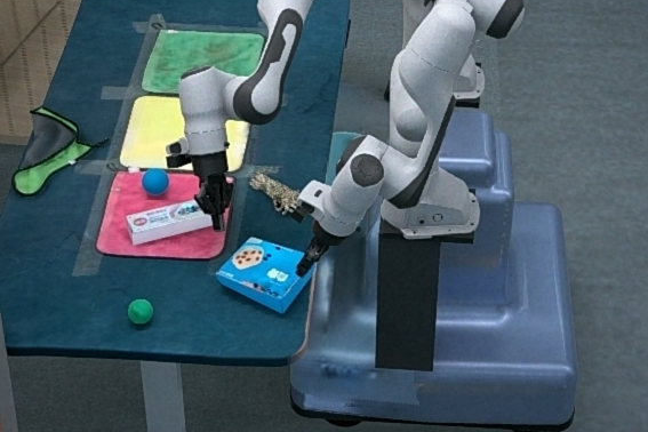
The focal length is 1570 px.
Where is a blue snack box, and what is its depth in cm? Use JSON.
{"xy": [272, 264], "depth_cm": 335.2}
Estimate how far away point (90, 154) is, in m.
3.689
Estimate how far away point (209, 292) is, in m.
3.353
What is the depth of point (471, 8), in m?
3.060
